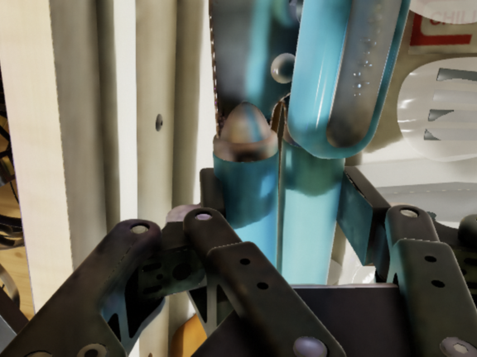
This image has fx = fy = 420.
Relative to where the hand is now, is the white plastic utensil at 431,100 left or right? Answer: right
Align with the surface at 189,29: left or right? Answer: left
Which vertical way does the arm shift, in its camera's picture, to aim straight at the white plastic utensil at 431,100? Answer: up
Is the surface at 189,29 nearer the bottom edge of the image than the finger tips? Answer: no
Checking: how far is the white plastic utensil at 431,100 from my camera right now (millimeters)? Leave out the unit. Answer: 180
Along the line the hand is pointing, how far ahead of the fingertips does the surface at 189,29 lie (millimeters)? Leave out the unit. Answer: 51
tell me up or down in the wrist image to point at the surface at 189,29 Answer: up
